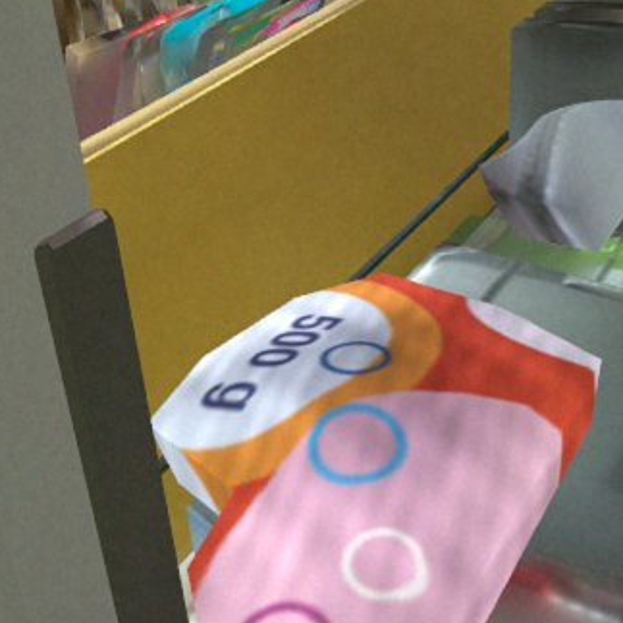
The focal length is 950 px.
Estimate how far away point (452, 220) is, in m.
0.46
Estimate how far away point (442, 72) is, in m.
0.43
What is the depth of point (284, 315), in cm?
21.9
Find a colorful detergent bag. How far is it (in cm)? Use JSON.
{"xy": [377, 602], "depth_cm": 14.4}
